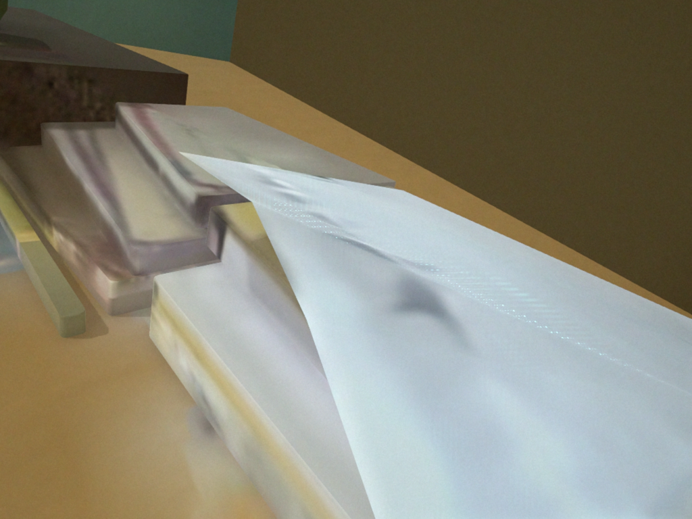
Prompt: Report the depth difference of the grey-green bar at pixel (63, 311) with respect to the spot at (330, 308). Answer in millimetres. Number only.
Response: 123

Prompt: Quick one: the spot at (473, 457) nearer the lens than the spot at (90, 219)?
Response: yep

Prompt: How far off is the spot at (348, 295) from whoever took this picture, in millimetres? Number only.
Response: 103

